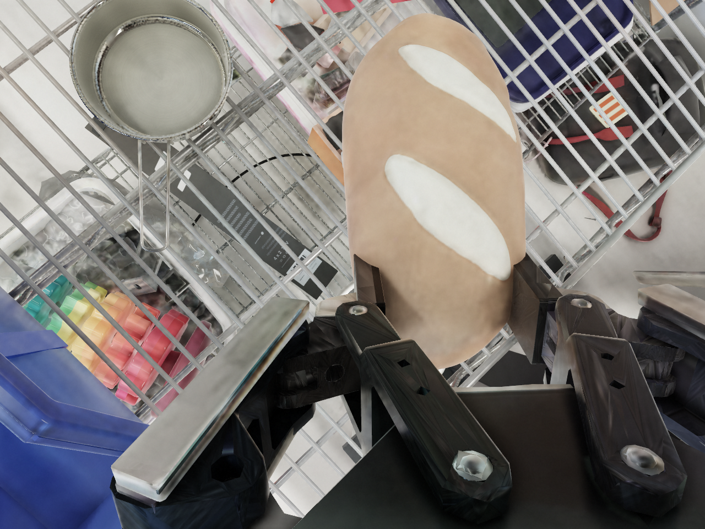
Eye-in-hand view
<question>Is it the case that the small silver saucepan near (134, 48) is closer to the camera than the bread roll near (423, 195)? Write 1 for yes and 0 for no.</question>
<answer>0</answer>
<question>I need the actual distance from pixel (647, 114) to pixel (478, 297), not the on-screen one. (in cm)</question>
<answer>116</answer>
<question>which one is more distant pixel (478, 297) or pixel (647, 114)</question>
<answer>pixel (647, 114)</answer>
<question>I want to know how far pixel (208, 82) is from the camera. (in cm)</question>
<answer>34</answer>
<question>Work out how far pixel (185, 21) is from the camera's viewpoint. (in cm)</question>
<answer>34</answer>
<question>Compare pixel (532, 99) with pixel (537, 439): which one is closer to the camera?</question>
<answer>pixel (537, 439)</answer>
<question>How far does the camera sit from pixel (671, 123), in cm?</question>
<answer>106</answer>
